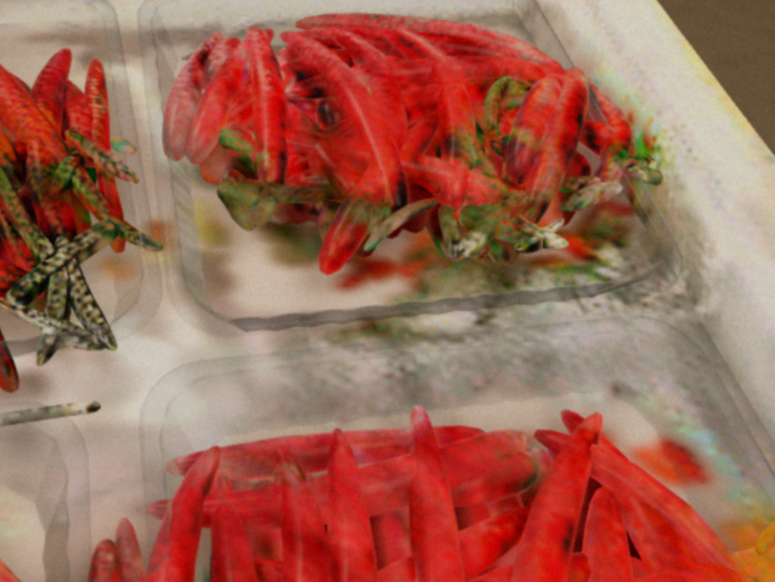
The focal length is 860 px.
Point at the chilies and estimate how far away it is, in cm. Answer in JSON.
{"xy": [291, 135], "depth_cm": 22.7}
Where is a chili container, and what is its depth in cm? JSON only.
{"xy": [290, 395], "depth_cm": 19.2}
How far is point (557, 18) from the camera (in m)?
0.281
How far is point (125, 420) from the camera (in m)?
0.194
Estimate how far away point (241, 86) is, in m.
0.245
